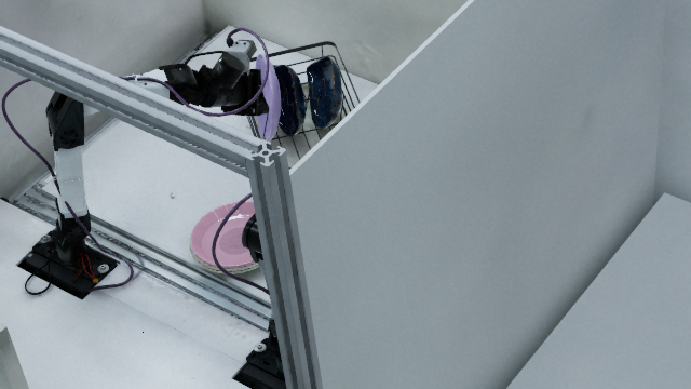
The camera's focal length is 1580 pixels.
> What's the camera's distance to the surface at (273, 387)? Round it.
3.1 metres
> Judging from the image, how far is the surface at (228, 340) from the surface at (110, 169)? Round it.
0.6 metres
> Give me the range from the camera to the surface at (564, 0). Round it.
2.7 metres
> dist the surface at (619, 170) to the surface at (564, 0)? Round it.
0.6 metres
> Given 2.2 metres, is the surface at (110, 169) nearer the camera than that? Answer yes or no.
no
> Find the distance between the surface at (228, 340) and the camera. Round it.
3.2 metres
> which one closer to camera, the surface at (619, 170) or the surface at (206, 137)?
the surface at (206, 137)
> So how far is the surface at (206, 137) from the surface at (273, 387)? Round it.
1.1 metres
